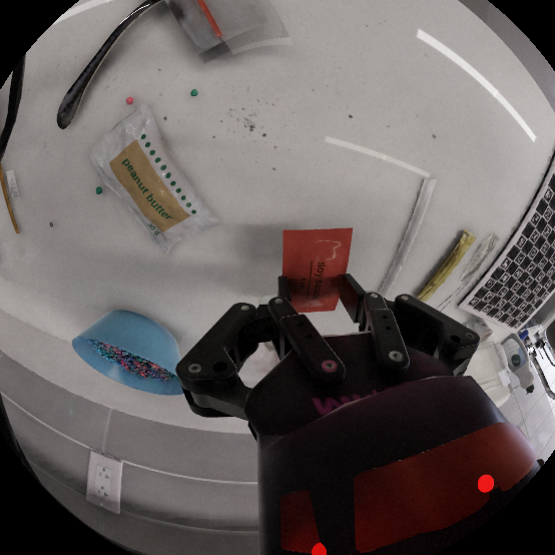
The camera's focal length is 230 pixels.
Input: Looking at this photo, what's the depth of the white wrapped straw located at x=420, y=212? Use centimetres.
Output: 16.5 cm
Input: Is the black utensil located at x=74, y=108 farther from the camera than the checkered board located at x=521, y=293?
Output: no
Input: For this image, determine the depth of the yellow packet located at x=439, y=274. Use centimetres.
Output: 21.6 cm
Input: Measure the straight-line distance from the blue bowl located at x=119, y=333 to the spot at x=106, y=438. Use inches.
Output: 11.3 in
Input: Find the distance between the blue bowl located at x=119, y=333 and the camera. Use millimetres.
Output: 209 mm
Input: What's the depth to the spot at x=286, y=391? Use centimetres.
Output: 7.1 cm
